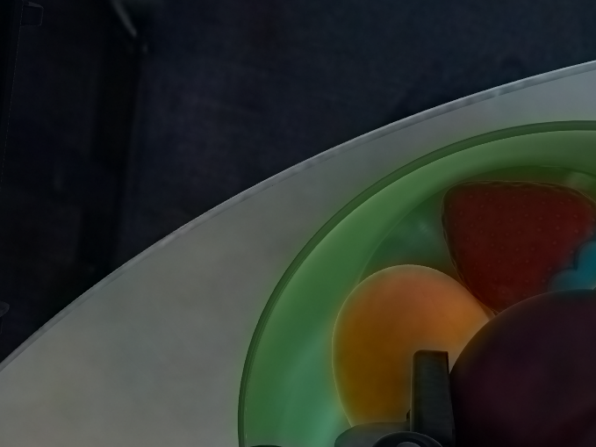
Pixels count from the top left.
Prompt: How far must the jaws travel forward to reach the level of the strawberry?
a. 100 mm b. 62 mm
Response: b

